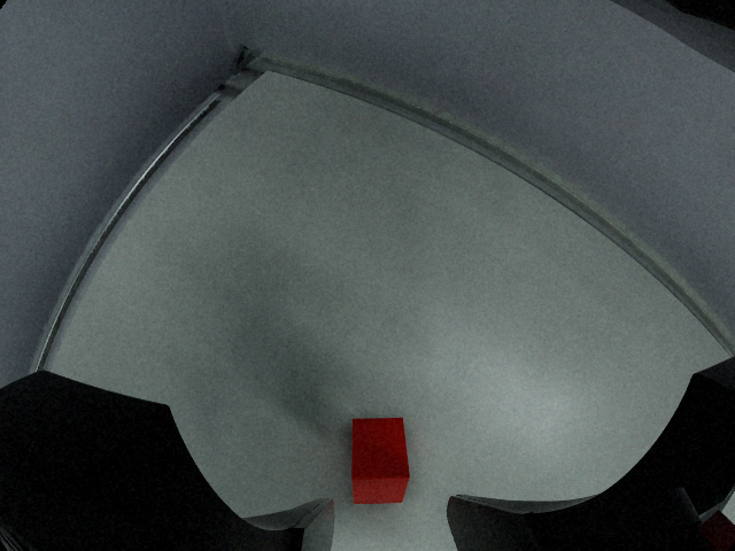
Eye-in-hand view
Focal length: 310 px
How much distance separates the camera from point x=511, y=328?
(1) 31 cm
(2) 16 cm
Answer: 2
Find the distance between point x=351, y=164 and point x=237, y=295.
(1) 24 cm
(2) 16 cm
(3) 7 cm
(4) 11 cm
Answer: 4
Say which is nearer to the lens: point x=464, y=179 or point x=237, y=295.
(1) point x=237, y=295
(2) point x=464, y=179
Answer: 1
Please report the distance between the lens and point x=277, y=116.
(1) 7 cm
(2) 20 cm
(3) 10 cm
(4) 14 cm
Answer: 2
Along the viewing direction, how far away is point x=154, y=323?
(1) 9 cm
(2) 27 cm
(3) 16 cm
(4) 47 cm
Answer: 3
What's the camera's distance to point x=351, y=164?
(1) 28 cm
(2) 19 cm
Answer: 2
